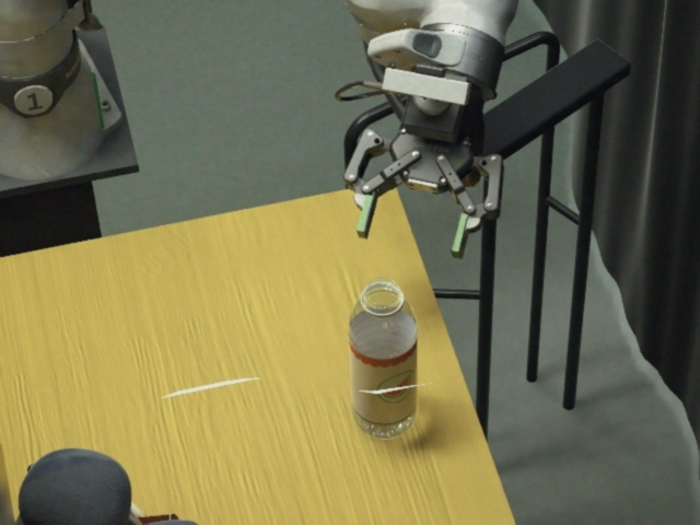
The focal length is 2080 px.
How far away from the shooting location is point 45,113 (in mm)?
2250

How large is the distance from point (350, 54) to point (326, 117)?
0.155 metres

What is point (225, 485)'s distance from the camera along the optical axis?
6.666ft

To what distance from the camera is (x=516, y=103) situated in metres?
2.449

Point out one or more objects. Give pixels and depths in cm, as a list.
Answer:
- clear plastic bottle [376,339]: 194.1 cm

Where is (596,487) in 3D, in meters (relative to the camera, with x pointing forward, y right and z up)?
(2.927, 0.348, -0.317)

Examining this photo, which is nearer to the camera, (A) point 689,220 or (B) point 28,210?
(B) point 28,210

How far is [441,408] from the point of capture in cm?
208.6

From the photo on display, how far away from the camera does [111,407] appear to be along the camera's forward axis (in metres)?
2.097

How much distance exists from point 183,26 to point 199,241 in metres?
1.388

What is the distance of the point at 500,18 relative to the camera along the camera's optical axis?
204.3cm

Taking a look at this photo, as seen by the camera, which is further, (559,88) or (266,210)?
(559,88)

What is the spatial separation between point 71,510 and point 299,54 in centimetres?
183.5

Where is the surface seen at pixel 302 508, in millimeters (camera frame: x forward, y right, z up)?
(2012, -46, -238)

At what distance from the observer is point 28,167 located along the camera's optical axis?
2298 mm

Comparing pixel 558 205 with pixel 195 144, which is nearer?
pixel 558 205

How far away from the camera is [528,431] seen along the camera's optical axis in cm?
299.3
